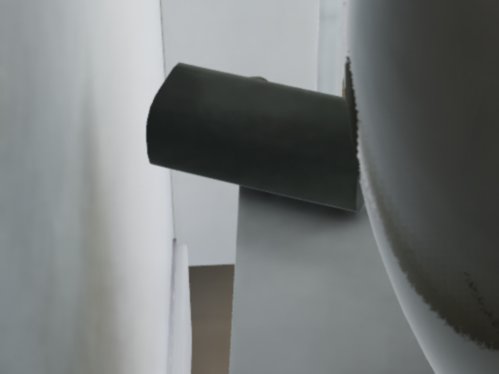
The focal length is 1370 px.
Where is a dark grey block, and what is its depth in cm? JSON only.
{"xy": [196, 116], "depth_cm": 53.2}
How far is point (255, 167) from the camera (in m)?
0.531
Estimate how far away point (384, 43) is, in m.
0.308
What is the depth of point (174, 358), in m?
1.072
